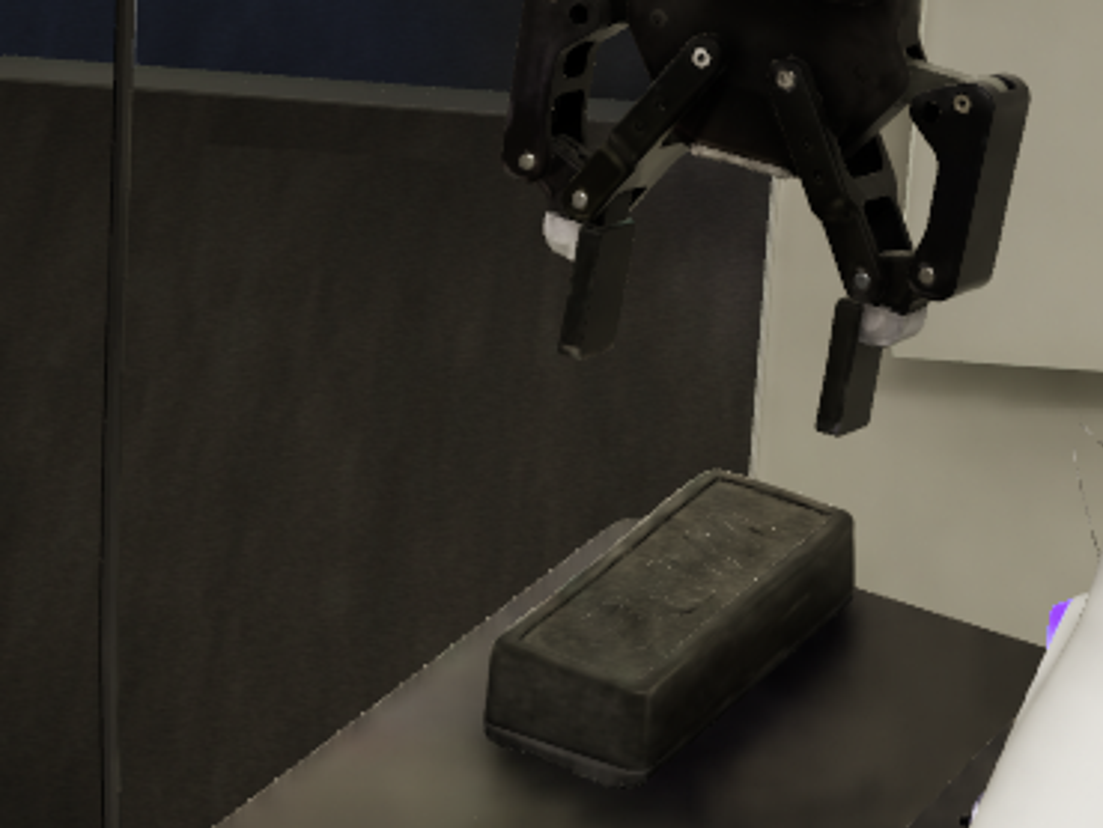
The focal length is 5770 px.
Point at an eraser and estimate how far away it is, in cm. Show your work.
Pixel: (666, 588)
Edge pixels: (605, 553), (736, 703)
Span in the image = √((736 − 605)² + (703 − 553)²) = 199 px
Physical span ≈ 5.7 cm
Depth = focal length × physical span / span in the image = 5770 × 5.7 / 199 = 165.3 cm
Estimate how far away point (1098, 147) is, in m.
1.990
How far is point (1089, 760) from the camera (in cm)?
130.2
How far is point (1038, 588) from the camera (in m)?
2.099
